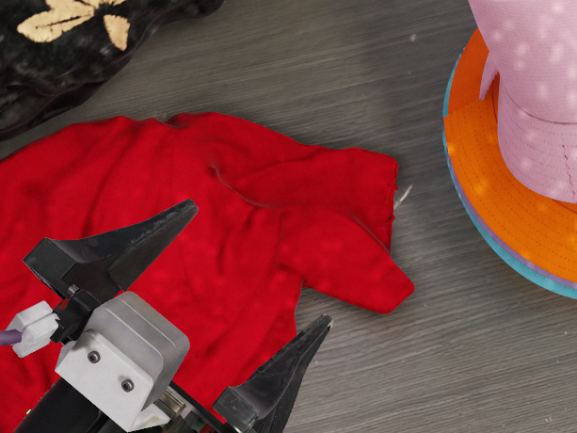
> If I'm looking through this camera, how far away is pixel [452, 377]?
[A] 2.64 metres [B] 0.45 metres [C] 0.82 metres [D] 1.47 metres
D
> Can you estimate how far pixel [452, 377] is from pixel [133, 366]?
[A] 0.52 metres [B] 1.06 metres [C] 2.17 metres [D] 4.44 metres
A
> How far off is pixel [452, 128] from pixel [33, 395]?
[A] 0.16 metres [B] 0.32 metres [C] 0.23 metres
B
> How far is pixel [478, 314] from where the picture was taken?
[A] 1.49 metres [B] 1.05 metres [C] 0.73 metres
A
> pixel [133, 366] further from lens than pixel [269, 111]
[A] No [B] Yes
A
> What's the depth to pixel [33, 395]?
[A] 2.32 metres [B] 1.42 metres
B
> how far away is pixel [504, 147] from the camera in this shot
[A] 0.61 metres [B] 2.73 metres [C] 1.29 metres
C
